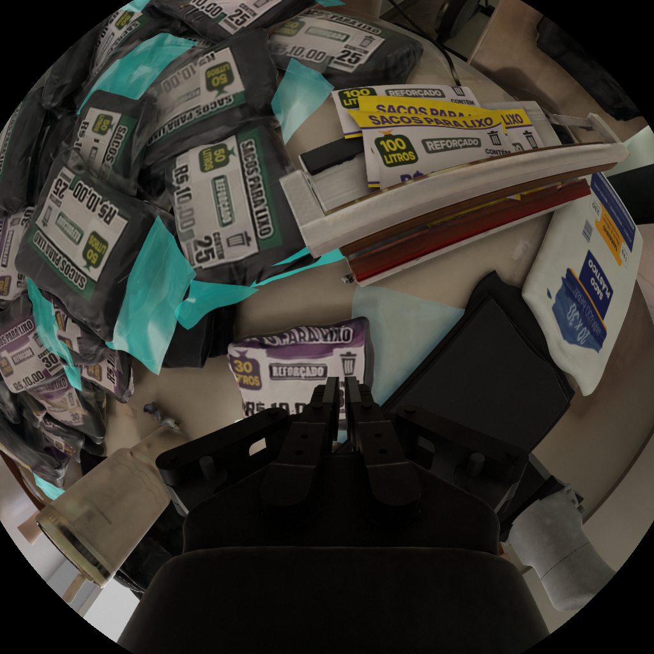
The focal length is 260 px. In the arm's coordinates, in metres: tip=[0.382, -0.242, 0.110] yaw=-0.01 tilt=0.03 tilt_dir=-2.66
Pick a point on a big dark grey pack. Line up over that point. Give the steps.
Big dark grey pack: at (103, 240)
Going straight down, the gripper lands at: (344, 347)
Offset right in the image ≈ -0.232 m
Offset up in the image ≈ 0.125 m
Image right, in the arm's axes = (cos(yaw), sin(yaw)) = (cos(-0.01), sin(-0.01)) = (1.000, -0.010)
Image up, in the arm's axes = (-sin(yaw), cos(yaw)) = (0.010, 1.000)
Move = offset right × image right + offset up × image up = -0.232 × (1.000, -0.010) + 0.125 × (0.010, 1.000) = (-0.231, 0.127) m
New position = tip + move = (0.382, -0.242) + (-0.231, 0.127) = (0.151, -0.115) m
Length of the move = √((-0.231)² + 0.127²) = 0.264 m
Lined up to begin with (within 0.02 m)? 0.264 ≥ 0.02, so no
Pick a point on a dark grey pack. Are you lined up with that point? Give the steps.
Dark grey pack: at (343, 59)
Going straight down, the gripper lands at: (344, 347)
Offset right in the image ≈ 0.012 m
Offset up in the image ≈ 0.322 m
Image right, in the arm's axes = (cos(yaw), sin(yaw)) = (cos(-0.01), sin(-0.01)) = (1.000, -0.010)
Image up, in the arm's axes = (-sin(yaw), cos(yaw)) = (0.010, 1.000)
Move = offset right × image right + offset up × image up = 0.012 × (1.000, -0.010) + 0.322 × (0.010, 1.000) = (0.015, 0.322) m
New position = tip + move = (0.382, -0.242) + (0.015, 0.322) = (0.397, 0.080) m
Length of the move = √(0.015² + 0.322²) = 0.322 m
Lined up (within 0.02 m)? 0.322 ≥ 0.02, so no
